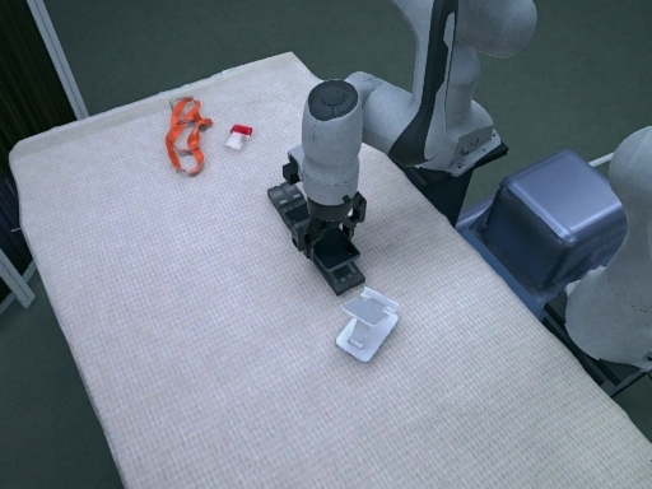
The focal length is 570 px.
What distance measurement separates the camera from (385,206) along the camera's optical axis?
1146 millimetres

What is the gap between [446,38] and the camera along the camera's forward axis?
2.410 feet

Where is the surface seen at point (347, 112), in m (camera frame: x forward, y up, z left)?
(0.757, 0.175, -0.028)

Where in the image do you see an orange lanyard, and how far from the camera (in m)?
(175, 116), 1.274 m

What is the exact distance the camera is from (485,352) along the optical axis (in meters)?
0.956

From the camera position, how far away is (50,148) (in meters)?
1.229

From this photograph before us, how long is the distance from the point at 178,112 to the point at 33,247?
43.0 cm

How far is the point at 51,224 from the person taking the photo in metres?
1.103

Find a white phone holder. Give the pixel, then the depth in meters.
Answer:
(358, 343), 0.935 meters

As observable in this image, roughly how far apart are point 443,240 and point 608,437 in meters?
0.431

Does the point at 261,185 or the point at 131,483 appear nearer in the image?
the point at 131,483

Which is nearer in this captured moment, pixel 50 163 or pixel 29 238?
pixel 29 238

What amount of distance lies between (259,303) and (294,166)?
0.255 meters

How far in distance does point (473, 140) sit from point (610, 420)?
0.587 metres

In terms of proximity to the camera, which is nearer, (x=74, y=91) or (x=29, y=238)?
(x=29, y=238)

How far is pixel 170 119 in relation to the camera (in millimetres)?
1292

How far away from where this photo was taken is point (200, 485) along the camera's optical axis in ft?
2.692

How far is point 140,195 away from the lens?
115.2 cm

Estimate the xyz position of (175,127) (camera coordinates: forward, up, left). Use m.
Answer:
(1.263, 0.259, 0.335)
